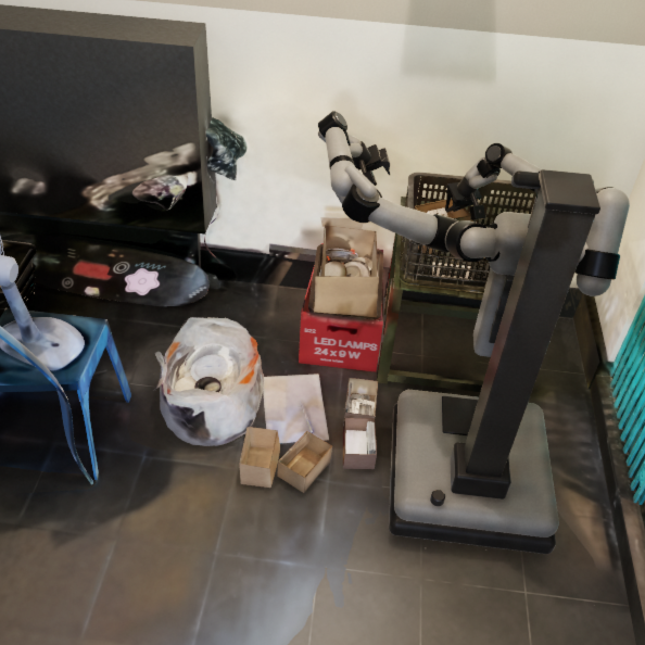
Give the depth of the green stand at (393, 304) relative to the camera. Report lengths in m.
2.56

Depth check: which is nearer the camera, the black skateboard at (190, 282) or the spot at pixel (337, 9)?
spot at pixel (337, 9)

From the spot at pixel (565, 36), how far is the green stand at (393, 304) in m?
0.99

In this picture, how far from the camera is the spot at pixel (256, 540) in m?
2.35

From the camera, how far is the spot at pixel (157, 563) in m?
2.28

Checking: how far is the spot at pixel (334, 605) from my camera right now in m?
2.23

